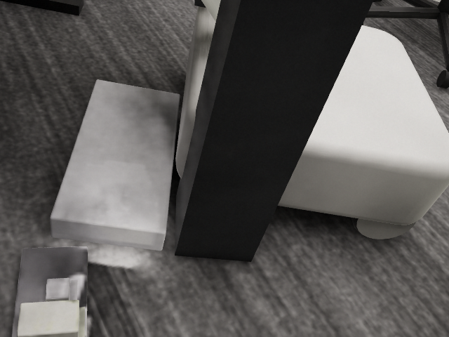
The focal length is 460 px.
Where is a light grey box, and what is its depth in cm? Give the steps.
Location: (132, 174)
Edge pixels: (70, 157), (172, 170)
Apparent size = √((172 - 70)² + (170 - 157)²) = 103 px
True size ≈ 18.9 cm
Depth = focal length × true size / apparent size = 460 × 18.9 / 103 = 84.4 cm
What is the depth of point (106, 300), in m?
0.72
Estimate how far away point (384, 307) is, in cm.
83.3
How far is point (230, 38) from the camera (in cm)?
51.7
